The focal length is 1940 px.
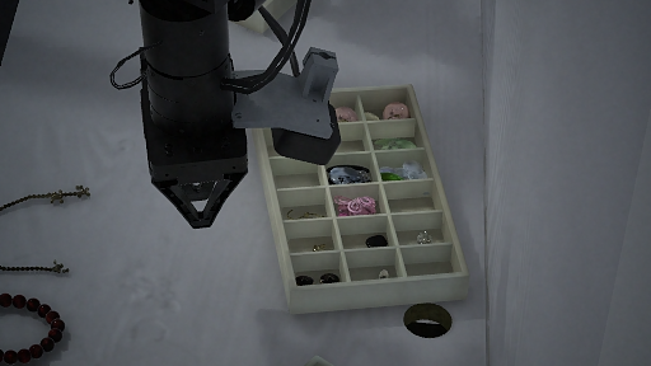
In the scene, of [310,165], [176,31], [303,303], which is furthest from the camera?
[310,165]

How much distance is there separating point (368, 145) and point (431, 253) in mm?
128

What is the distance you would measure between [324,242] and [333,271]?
0.033 m

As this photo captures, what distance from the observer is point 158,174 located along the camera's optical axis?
1.294 metres

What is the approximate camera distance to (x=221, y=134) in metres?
1.308

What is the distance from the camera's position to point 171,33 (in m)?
1.239

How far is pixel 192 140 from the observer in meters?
1.304

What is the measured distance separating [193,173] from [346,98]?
0.315m

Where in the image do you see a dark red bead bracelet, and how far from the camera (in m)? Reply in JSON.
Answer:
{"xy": [56, 331], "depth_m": 1.381}

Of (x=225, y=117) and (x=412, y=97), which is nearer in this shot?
(x=225, y=117)

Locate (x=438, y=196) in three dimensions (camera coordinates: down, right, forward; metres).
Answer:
(0.010, 0.087, 1.495)

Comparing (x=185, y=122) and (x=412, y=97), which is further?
(x=412, y=97)

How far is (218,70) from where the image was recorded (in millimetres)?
1274

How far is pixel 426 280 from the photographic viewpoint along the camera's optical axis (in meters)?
1.418

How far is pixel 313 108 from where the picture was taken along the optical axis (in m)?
1.329

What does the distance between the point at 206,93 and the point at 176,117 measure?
29 mm

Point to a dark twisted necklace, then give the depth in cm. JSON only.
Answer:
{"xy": [60, 195], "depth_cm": 150.1}

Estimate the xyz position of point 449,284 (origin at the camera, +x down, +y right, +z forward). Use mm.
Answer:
(74, 91, 1425)

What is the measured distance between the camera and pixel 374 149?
5.125ft
